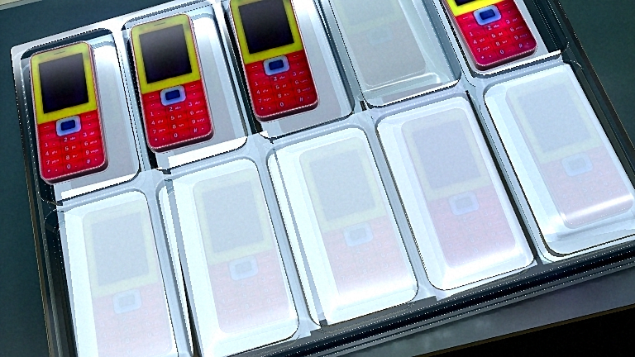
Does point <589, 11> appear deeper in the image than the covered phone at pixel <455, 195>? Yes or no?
Yes.

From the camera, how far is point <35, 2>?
It's 0.719 meters away.

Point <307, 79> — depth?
It's 0.618 meters away.

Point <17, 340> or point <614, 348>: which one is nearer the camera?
Point <17, 340> sits closer.

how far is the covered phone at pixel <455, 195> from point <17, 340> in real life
About 0.351 meters, straight-line.

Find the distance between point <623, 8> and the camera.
It's 0.658 meters away.

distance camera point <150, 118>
Roughly 0.618 meters from the viewpoint.

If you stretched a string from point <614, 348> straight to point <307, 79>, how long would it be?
approx 0.468 meters

